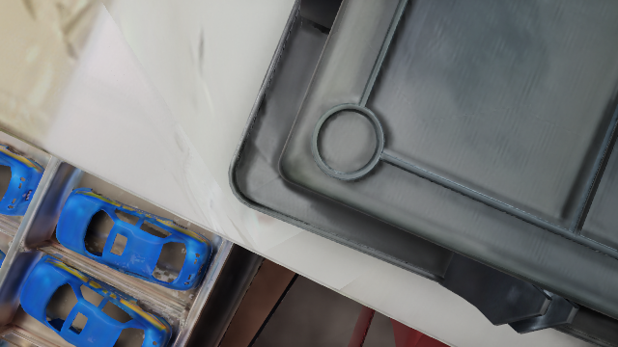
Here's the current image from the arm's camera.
Input: I want to know how far the spot at pixel <614, 97> is from the camera. [inches]
Output: Approximately 5.7 inches.
Input: In the actual world, the spot at pixel <295, 196> is how far from the spot at pixel <559, 256> (inches)?
Output: Close to 4.3 inches.
Input: i need the depth for the spot at pixel <176, 302>
[inches]
Output: Maybe 18.8 inches.
Input: In terms of distance to the camera, which is greater: the spot at pixel <559, 256> or the spot at pixel <264, 301>?
Output: The spot at pixel <264, 301> sits farther back.
